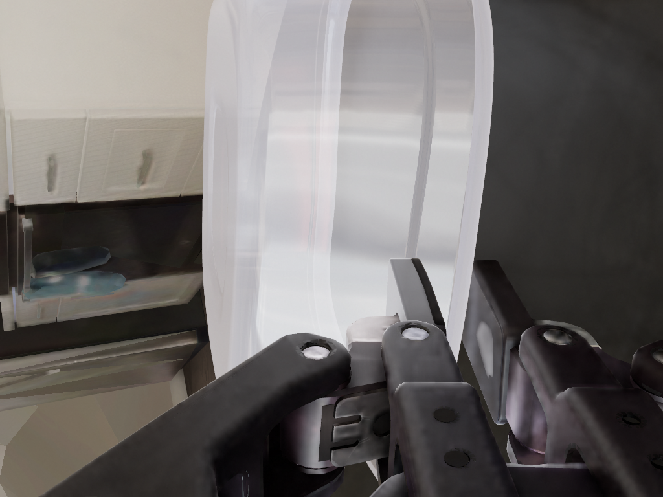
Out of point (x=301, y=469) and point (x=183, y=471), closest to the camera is point (x=183, y=471).
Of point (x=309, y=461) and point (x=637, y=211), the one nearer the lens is point (x=309, y=461).
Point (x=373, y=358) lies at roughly 125 millimeters from the camera.
